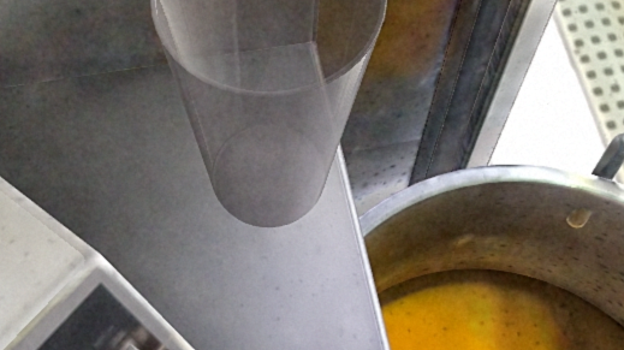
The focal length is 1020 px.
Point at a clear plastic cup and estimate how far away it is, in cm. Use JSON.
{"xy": [298, 10], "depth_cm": 46.8}
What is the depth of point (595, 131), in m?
1.51
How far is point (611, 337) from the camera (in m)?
0.92
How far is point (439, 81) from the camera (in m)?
0.74
